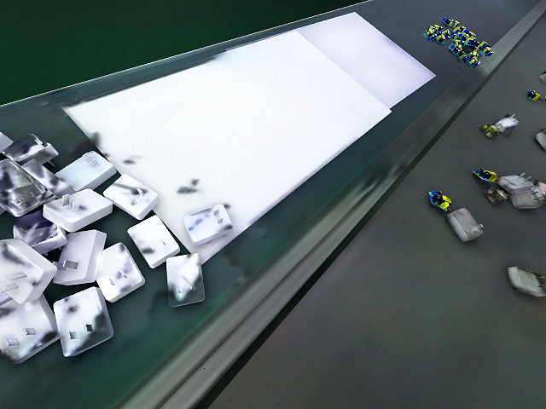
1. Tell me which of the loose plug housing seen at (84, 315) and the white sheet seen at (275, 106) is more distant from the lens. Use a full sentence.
Comparing how far the loose plug housing seen at (84, 315) and the white sheet seen at (275, 106) are from the camera, the farther is the white sheet.
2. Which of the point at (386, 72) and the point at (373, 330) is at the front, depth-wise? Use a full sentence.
Of the point at (386, 72) and the point at (373, 330), the lower depth value goes to the point at (373, 330).
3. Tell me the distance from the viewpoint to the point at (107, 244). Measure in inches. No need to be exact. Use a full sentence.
Measured from the camera, the point at (107, 244) is 11 inches away.
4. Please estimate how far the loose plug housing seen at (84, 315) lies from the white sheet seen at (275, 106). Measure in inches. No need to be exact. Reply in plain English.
Straight-line distance, the loose plug housing seen at (84, 315) to the white sheet seen at (275, 106): 16 inches.
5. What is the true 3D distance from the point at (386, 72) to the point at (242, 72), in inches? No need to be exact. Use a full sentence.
The point at (242, 72) lies at a distance from the point at (386, 72) of about 15 inches.
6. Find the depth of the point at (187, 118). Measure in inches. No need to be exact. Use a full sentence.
From where the picture was taken, the point at (187, 118) is about 16 inches away.
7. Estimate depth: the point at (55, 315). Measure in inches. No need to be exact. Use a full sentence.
In this image, the depth of the point at (55, 315) is roughly 10 inches.
